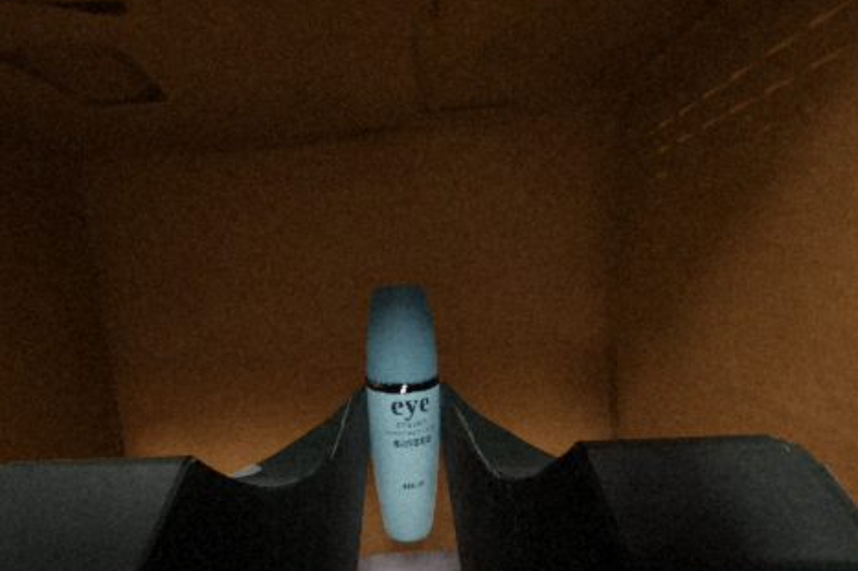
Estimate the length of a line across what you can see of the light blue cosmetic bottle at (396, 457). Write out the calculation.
Physical span ≈ 2.3 cm
Edges: (371, 457), (439, 457)
Span in the image = 439 - 371 = 68 px
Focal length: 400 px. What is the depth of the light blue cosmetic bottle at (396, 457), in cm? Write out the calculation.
Distance = focal length * physical span / span in the image = 400 * 2.3 / 68 = 13.5 cm
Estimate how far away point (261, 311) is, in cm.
15.8
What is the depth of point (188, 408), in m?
0.162
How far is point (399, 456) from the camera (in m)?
0.132
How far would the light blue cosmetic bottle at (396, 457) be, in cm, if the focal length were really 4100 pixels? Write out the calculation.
Distance = focal length * physical span / span in the image = 4100 * 2.3 / 68 = 138.7 cm
